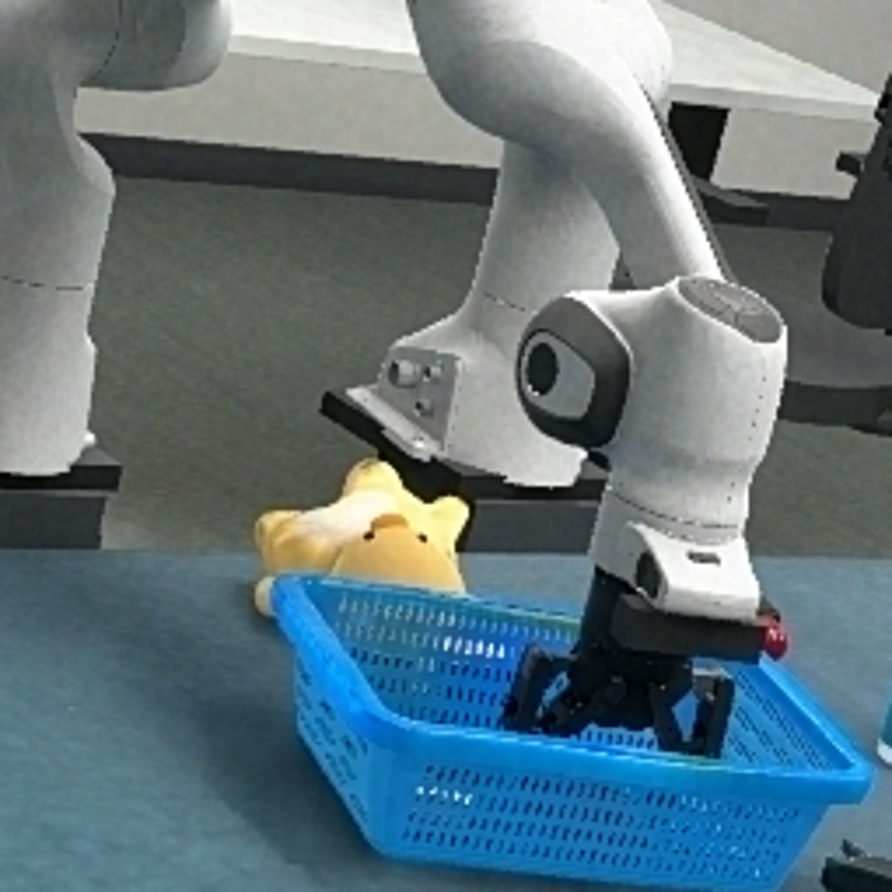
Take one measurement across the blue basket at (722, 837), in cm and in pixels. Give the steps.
True span ≈ 36.4 cm
Edge pixels: (297, 708), (874, 785)
Span in pixels = √((874 − 297)² + (785 − 708)²) = 582 px
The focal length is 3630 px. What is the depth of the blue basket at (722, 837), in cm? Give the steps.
Depth = focal length × true span ÷ span in pixels = 3630 × 36.4 ÷ 582 = 227.0 cm
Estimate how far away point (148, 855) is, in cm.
211.6
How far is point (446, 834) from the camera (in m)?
2.192
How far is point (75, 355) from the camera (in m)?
2.697
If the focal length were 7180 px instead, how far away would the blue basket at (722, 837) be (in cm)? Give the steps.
Depth = focal length × true span ÷ span in pixels = 7180 × 36.4 ÷ 582 = 449.1 cm
